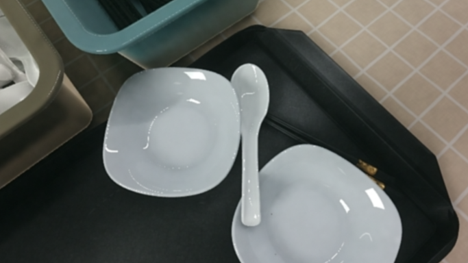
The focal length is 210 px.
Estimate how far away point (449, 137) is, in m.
0.23
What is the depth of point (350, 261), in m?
0.18
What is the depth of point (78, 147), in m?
0.21
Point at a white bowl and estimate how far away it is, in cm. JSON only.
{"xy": [181, 144], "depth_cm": 22.1}
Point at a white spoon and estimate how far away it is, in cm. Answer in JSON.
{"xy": [253, 104], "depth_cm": 22.8}
